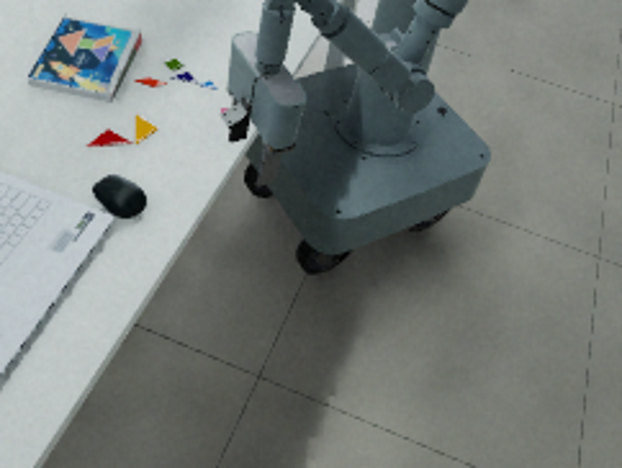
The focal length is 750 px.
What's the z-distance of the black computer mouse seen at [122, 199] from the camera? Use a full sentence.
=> The photo places the black computer mouse seen at [122, 199] at a depth of 1.21 m.
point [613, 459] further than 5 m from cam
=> No.
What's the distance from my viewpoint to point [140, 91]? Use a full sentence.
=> From the look of it, point [140, 91] is 1.41 m from the camera.
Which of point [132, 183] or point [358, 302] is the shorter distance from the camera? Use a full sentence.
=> In the comparison between point [132, 183] and point [358, 302], the closer to the camera is point [132, 183].
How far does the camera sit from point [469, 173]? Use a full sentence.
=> The estimated depth of point [469, 173] from the camera is 1.96 m.
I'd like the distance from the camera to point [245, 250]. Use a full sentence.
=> From the look of it, point [245, 250] is 2.14 m from the camera.
